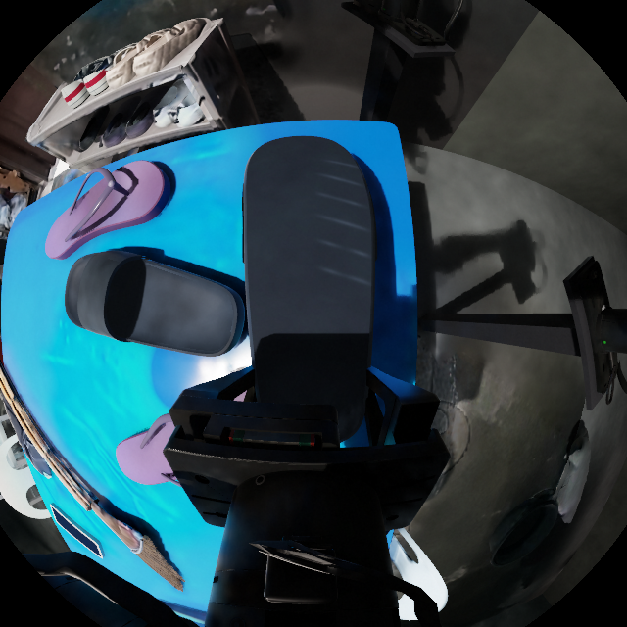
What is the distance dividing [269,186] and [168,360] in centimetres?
20.8

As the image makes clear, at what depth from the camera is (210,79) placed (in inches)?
15.63

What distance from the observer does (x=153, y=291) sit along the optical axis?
236 millimetres

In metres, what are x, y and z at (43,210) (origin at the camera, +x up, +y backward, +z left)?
(0.191, -0.266, 0.499)

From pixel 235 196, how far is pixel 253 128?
0.095 m

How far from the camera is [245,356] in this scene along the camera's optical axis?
9.84 inches

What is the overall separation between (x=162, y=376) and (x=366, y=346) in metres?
0.231

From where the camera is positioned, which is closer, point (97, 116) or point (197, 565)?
point (197, 565)

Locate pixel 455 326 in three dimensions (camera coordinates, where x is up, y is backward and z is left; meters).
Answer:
(-0.039, -0.698, -0.422)

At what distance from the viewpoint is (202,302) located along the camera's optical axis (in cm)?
23.3

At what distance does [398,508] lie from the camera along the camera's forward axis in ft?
0.274

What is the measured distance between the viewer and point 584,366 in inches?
9.03

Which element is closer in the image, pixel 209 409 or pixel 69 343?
pixel 209 409

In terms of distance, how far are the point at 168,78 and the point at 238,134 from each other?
0.313 metres

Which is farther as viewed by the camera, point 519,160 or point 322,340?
point 519,160

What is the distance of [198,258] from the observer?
25.2 centimetres

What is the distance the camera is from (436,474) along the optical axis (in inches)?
2.96

